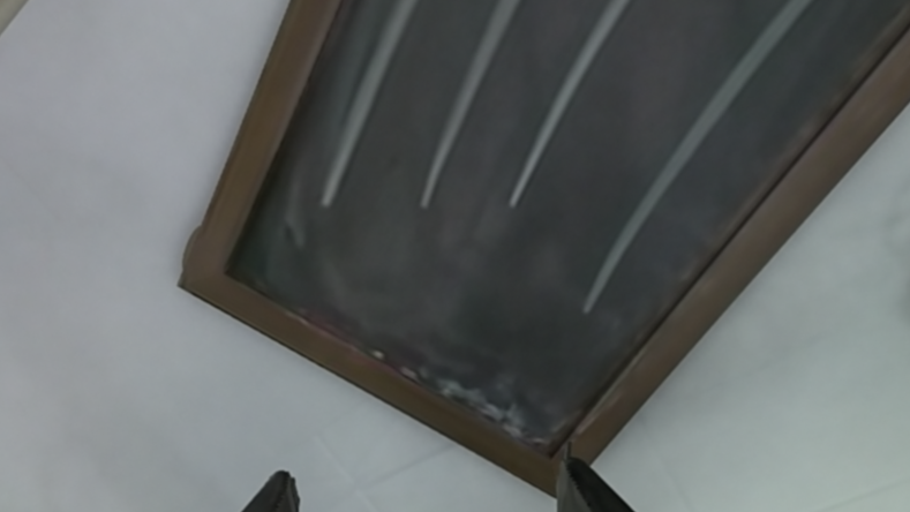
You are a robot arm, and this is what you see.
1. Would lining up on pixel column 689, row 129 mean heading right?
yes
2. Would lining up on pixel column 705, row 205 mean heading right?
yes
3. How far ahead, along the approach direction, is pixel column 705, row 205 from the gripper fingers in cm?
17.5
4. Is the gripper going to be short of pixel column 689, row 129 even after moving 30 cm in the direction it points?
no
